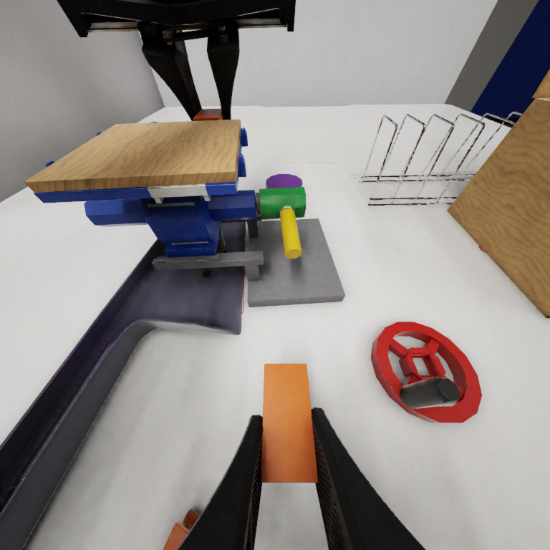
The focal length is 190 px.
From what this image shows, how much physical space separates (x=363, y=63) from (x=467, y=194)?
2.667ft

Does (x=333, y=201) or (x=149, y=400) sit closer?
(x=149, y=400)

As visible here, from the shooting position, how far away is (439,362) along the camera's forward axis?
0.148m

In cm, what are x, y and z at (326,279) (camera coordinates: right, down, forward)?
(5.5, 0.5, 20.0)

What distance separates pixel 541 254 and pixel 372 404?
23.1 centimetres

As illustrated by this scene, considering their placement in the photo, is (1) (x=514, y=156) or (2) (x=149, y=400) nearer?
(2) (x=149, y=400)

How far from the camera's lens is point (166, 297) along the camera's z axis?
0.656 ft

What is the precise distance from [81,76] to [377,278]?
0.836 metres

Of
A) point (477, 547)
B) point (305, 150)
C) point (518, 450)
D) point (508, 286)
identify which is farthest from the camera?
point (305, 150)

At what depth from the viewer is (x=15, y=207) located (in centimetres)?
32.1

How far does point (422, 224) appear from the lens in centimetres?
27.9

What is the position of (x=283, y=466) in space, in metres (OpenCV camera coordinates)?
(0.004, 0.082, 0.081)

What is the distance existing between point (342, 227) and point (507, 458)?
25.0 cm

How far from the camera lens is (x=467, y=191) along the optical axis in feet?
0.873

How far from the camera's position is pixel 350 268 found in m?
0.227

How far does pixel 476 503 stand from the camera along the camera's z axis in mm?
111

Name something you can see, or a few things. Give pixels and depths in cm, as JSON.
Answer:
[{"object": "grey stand", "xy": [297, 278], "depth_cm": 20.1}, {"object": "silver wire rack", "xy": [452, 198], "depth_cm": 30.1}, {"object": "handwheel", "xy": [414, 397], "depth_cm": 12.0}, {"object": "blue mechanical apparatus", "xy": [200, 227], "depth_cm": 15.4}, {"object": "clip", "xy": [283, 417], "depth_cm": 9.1}, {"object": "green cylinder", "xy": [273, 205], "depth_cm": 16.5}]

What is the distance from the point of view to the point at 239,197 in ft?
0.538
